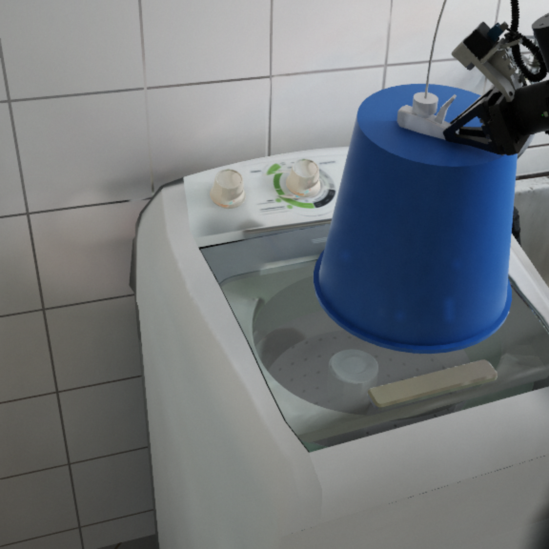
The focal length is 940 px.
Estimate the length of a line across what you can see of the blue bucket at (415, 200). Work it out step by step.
Actual size ≈ 29.4 cm
Opposite edges: (394, 350), (452, 142)
Size in the image = sqrt((452 - 394)^2 + (350 - 142)^2) = 216 px
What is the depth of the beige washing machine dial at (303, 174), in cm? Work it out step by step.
Actual size ≈ 6.1 cm
Opposite edges: (303, 159), (303, 197)
Size in the image = 197 - 159 = 38 px
Distance = focal length * actual size / size in the image = 940 * 6.1 / 38 = 150.9 cm
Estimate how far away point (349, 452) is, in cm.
117.3
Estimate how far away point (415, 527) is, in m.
1.293
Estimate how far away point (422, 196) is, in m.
1.158
